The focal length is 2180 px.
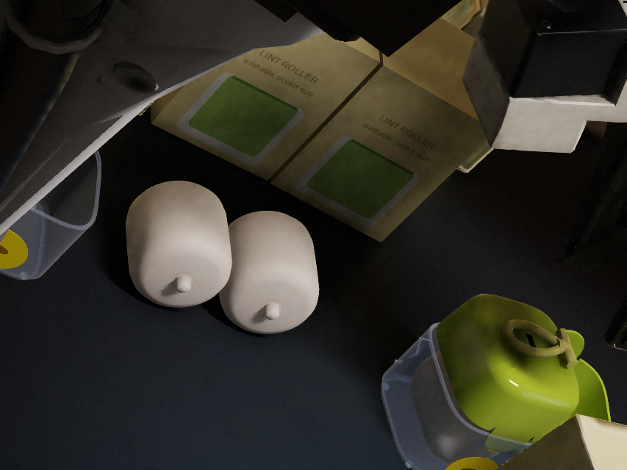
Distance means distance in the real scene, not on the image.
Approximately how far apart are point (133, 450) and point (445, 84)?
0.194m

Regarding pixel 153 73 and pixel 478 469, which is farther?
pixel 478 469

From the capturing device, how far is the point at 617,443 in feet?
2.277

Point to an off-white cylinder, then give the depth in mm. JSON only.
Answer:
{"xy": [195, 250], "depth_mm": 685}

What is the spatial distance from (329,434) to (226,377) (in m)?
0.042

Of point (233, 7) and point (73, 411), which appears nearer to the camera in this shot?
point (233, 7)

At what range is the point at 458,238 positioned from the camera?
84.6cm

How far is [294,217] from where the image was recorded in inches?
30.92

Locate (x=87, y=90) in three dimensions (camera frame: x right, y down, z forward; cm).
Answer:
(-2.9, -1.9, 28.3)

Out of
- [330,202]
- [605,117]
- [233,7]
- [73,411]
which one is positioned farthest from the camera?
[330,202]

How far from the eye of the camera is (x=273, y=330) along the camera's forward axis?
2.366 feet

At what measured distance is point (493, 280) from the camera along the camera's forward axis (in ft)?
2.765

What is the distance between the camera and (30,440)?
0.630 meters

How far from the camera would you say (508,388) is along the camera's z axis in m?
0.705

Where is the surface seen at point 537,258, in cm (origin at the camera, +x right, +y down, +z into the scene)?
(9.0, 0.9, 87.4)

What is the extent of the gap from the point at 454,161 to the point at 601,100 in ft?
0.631

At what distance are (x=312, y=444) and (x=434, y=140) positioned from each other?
129mm

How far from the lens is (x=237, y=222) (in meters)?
0.721
